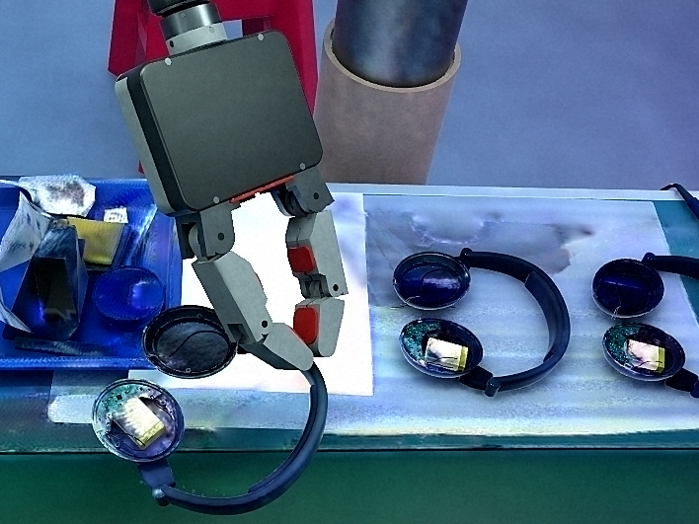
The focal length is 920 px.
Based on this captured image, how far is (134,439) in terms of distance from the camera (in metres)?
0.72

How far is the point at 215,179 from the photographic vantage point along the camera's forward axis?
687 millimetres

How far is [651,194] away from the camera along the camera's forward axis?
110.0 centimetres

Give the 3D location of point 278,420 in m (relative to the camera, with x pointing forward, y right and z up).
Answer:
(0.844, -0.065, -0.147)

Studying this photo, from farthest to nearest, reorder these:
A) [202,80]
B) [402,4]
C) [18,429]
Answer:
[402,4], [18,429], [202,80]

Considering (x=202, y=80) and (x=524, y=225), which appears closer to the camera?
(x=202, y=80)

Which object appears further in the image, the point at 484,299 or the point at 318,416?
the point at 484,299

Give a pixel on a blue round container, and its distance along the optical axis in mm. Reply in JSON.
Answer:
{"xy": [138, 287], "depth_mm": 874}

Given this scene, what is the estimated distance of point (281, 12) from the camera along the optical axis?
1.85 metres

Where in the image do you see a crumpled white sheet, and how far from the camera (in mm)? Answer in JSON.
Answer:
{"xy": [45, 196], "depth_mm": 942}

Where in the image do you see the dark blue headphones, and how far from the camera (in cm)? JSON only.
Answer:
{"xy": [131, 410], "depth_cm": 73.0}

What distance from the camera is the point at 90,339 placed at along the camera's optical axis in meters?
0.87

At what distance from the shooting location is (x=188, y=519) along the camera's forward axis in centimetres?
77.7

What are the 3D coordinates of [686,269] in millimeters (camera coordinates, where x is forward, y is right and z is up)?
(1014, 366, -9)

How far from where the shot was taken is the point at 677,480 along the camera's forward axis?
0.87 meters

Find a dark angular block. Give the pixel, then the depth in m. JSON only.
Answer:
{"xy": [61, 249], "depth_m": 0.847}

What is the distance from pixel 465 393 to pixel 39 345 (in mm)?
408

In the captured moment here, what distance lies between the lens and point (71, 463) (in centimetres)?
79.5

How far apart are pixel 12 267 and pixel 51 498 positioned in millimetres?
255

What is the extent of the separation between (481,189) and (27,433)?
56.5 cm

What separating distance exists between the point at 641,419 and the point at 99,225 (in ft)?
1.89
